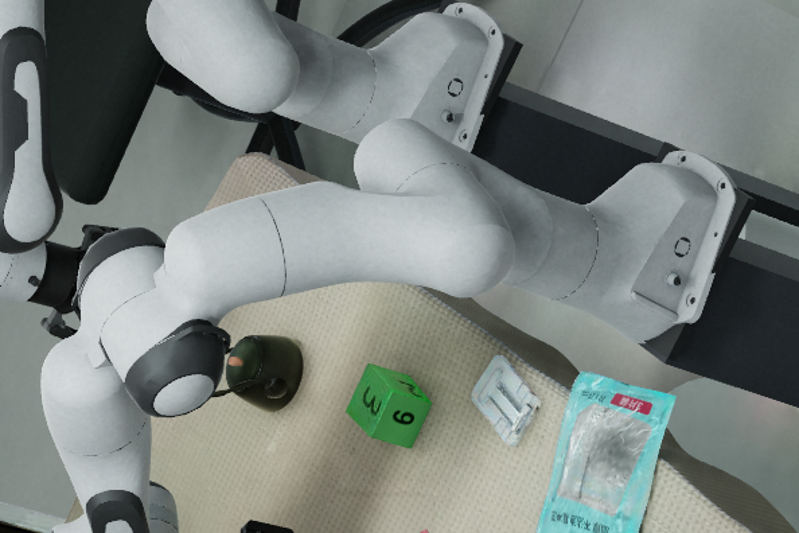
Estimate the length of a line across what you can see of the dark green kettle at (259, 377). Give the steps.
Actual size ≈ 9.1 cm
Opposite edges: (252, 404), (272, 335)
Size in pixels = √((272 − 252)² + (404 − 335)²) = 72 px
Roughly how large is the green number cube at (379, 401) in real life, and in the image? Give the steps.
Actual size ≈ 9.1 cm
Opposite edges: (355, 390), (423, 421)
Size in pixels = √((423 − 355)² + (421 − 390)²) = 75 px
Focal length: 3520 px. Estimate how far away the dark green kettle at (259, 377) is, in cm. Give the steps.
Depth = focal length × actual size / size in pixels = 3520 × 9.1 / 72 = 444.9 cm
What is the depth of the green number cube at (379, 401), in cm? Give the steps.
Depth = focal length × actual size / size in pixels = 3520 × 9.1 / 75 = 427.1 cm
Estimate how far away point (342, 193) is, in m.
3.704
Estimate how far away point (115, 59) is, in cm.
545.2
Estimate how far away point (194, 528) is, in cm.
453.2
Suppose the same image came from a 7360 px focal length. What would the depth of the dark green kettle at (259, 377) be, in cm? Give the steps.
Depth = focal length × actual size / size in pixels = 7360 × 9.1 / 72 = 930.2 cm
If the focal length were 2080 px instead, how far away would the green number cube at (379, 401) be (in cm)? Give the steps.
Depth = focal length × actual size / size in pixels = 2080 × 9.1 / 75 = 252.4 cm
